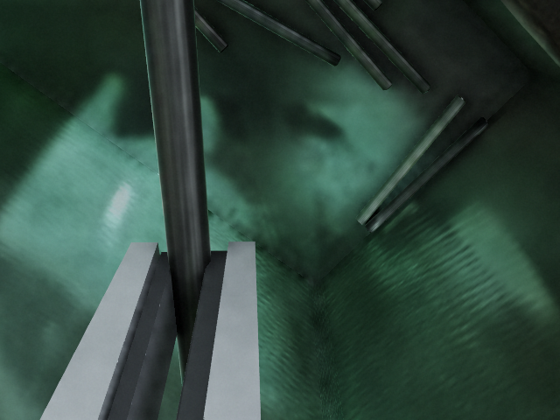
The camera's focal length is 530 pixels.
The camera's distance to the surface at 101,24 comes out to twenty-six centimetres.
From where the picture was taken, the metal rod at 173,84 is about six centimetres away.
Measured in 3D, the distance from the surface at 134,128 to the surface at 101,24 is five centimetres.
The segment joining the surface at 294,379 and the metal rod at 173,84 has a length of twenty-one centimetres.
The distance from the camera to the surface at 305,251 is thirty-three centimetres.
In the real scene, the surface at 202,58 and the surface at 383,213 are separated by thirteen centimetres, point to point.
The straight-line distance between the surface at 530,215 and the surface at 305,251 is fourteen centimetres.
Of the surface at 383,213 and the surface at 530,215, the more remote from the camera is the surface at 383,213.
